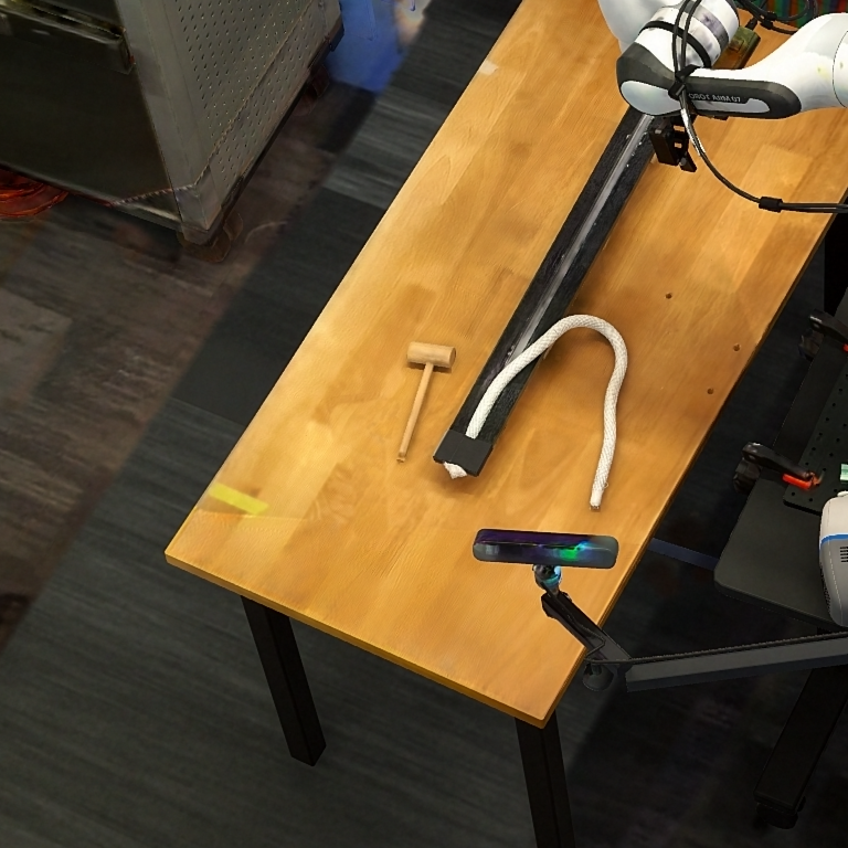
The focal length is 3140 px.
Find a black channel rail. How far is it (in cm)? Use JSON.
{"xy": [589, 209], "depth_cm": 456.2}
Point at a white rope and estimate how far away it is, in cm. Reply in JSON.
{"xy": [612, 334], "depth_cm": 448.5}
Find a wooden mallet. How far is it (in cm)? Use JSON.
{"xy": [427, 357], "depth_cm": 450.3}
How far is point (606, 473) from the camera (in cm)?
437.7
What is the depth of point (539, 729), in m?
4.407
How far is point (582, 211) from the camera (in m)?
4.562
